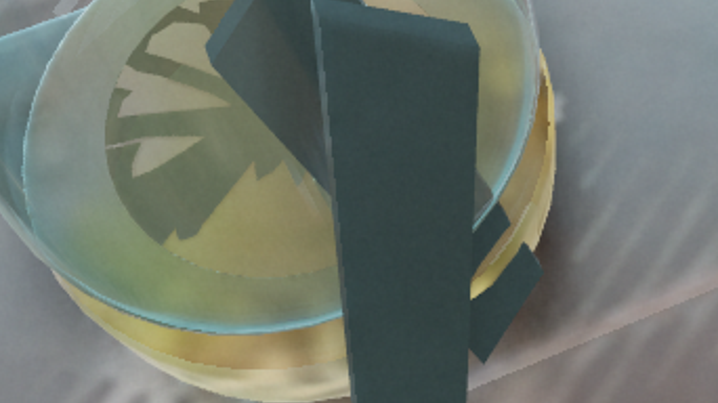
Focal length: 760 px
Input: Depth to the spot at pixel column 691, row 351, please. Answer in mm.
Output: Roughly 106 mm
Input: I want to know how far the spot at pixel column 242, row 372 is from the camera. Answer in mm.
Output: Roughly 94 mm
Input: Camera-to-spot at pixel column 433, row 366 range, in mm?
Output: Roughly 62 mm
Input: Find the distance between the spot at pixel column 433, row 359 and the camera. Answer in mm.
Output: Roughly 61 mm
Input: how far is it the spot at pixel column 691, row 351 to the spot at pixel column 444, row 385
Answer in mm.
Output: Roughly 61 mm
Input: The spot at pixel column 444, row 385 and the spot at pixel column 53, row 286: which of them is farther from the lens?
Output: The spot at pixel column 53, row 286
